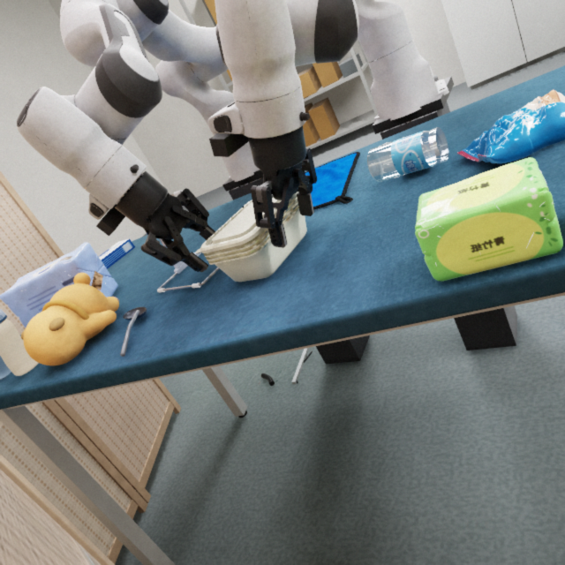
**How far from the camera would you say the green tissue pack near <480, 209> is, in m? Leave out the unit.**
0.452

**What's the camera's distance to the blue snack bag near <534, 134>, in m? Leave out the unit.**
0.652

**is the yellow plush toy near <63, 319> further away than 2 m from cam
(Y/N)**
N

